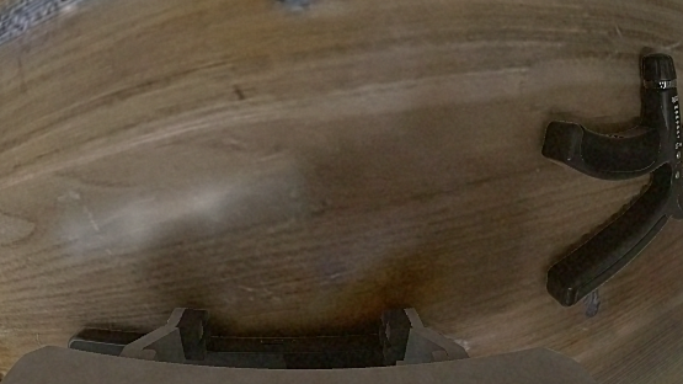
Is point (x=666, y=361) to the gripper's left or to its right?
right
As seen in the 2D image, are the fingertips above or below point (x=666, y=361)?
above
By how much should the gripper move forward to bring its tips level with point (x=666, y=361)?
approx. 6 millimetres
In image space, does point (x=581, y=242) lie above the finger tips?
yes
